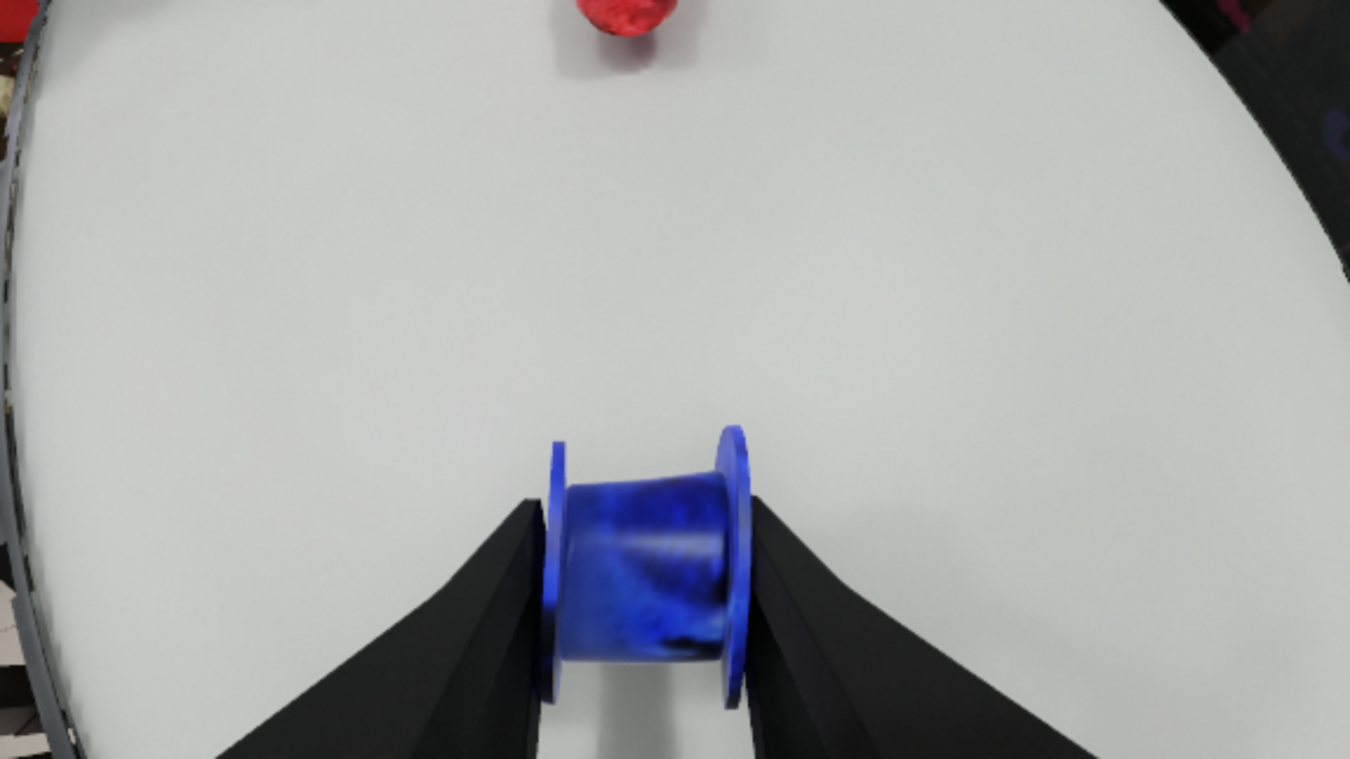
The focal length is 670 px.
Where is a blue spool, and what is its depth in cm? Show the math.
Location: (671, 583)
Endpoints: (545, 562), (749, 567)
Span in pixels = √((749 - 545)² + (567 - 562)²) = 204 px
Actual span ≈ 2.8 cm
Depth = focal length · actual span / span in pixels = 670 · 2.8 / 204 = 9.2 cm
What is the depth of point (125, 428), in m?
0.158
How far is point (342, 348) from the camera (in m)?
0.165
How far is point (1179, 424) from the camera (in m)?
0.163
